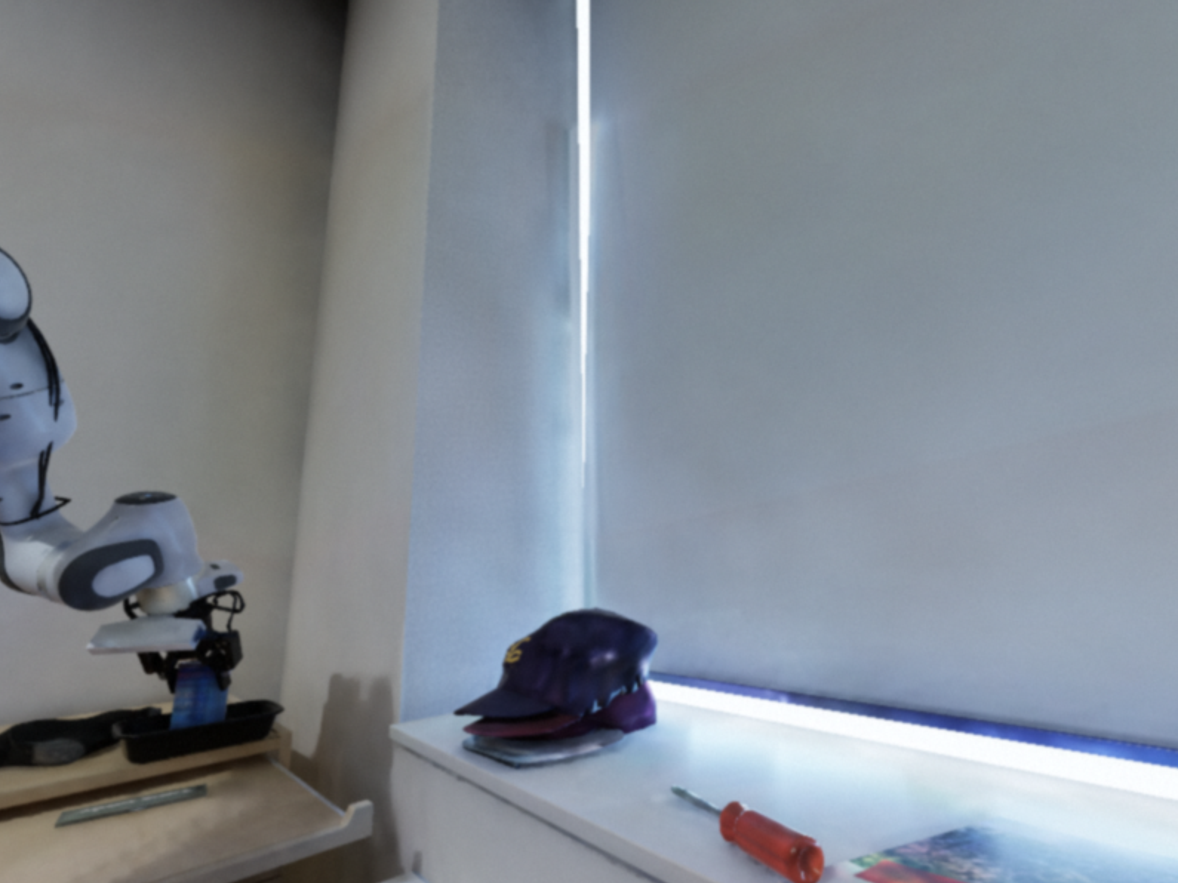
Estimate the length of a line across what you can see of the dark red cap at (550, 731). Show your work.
True size ≈ 25.0 cm
Edge pixels: (468, 750), (656, 708)
Size in the image = √((656 - 468)² + (750 - 708)²) = 193 px
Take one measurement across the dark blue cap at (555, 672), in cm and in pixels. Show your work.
True size ≈ 11.7 cm
Edge pixels: (554, 616), (556, 712)
Size in the image = √((556 - 554)² + (712 - 616)²) = 96 px
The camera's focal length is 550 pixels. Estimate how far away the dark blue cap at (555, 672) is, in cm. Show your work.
Depth = focal length · true size / size in the image = 550 · 11.7 / 96 = 67.0 cm
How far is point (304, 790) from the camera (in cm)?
80.1
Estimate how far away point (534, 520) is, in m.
1.072
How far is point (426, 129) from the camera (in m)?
1.099
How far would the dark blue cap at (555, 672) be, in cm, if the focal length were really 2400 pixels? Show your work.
Depth = focal length · true size / size in the image = 2400 · 11.7 / 96 = 292.5 cm
